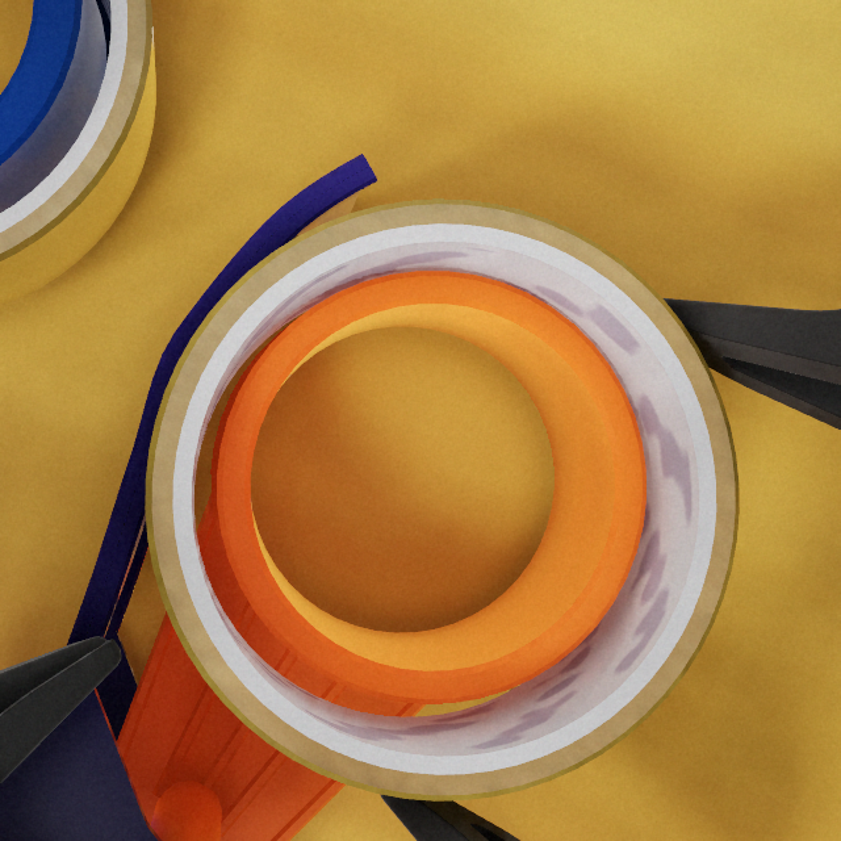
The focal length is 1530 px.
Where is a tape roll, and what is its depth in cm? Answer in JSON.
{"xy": [582, 695], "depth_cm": 24.1}
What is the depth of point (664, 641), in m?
0.233
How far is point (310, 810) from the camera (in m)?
0.298
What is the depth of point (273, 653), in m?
0.299
